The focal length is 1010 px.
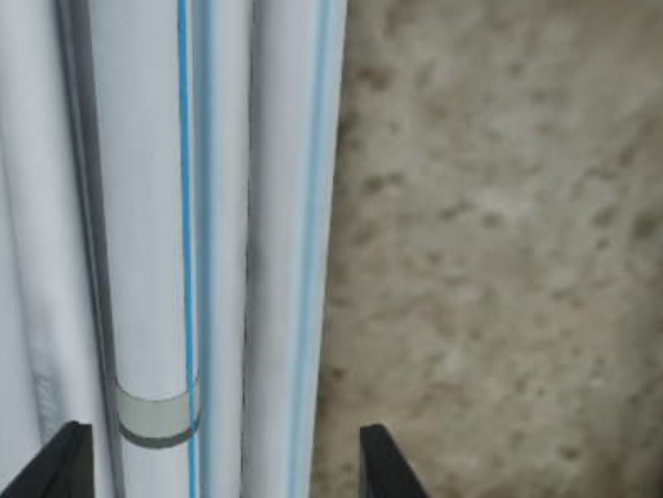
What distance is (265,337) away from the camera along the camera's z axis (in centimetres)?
21.3

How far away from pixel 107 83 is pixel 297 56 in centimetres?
3.4

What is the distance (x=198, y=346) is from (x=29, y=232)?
0.151 ft

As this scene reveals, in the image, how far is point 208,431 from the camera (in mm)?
225

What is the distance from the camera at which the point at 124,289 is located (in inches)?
7.37

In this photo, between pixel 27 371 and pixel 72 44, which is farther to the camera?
pixel 27 371

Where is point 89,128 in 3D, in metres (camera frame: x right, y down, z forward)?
(-0.044, -0.022, 0.184)

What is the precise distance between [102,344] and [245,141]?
5.4 cm

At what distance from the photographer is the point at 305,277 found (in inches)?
8.07

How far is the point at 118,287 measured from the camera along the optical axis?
18.8cm

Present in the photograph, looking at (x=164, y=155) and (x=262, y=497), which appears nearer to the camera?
(x=164, y=155)

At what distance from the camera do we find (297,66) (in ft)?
0.589

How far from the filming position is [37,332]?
19.6 cm

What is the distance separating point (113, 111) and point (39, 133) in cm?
1.6

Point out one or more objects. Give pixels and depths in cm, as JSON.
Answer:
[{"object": "long white pipe", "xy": [153, 381], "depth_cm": 19.8}]

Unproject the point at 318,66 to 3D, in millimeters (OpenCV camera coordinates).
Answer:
(-2, -32, 181)

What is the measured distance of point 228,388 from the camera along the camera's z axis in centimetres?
22.1

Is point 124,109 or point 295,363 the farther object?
point 295,363
